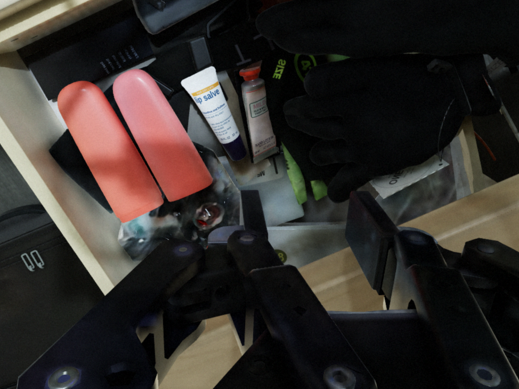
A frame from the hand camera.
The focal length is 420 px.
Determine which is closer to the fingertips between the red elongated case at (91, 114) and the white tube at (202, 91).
The white tube
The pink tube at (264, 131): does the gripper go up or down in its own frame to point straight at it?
Down
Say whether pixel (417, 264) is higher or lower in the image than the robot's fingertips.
Lower
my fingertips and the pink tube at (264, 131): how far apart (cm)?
20.6 cm
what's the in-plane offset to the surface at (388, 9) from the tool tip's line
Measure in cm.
Right 7.3 cm, up 7.6 cm
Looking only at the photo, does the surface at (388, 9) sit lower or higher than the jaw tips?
Higher
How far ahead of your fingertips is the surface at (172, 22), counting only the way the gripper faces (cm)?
16.7 cm
